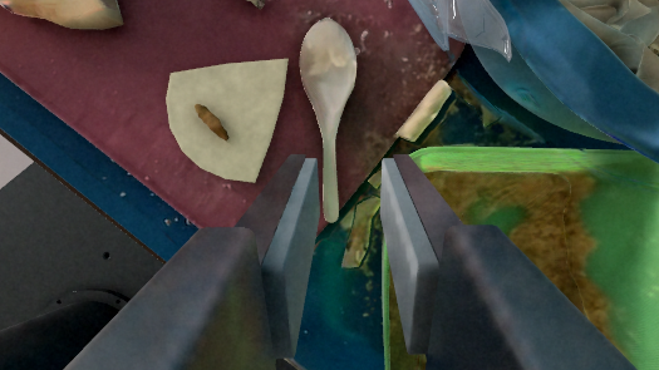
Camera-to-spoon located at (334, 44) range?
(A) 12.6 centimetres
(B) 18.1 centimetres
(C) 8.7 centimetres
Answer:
B
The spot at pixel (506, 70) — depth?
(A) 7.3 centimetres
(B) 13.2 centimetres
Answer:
B
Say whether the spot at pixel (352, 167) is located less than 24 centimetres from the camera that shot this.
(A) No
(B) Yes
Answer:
B
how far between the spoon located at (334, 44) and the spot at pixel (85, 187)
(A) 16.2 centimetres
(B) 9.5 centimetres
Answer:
A
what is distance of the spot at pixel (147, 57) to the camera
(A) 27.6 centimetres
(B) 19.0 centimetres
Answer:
B
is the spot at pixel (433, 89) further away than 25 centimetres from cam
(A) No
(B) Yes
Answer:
A
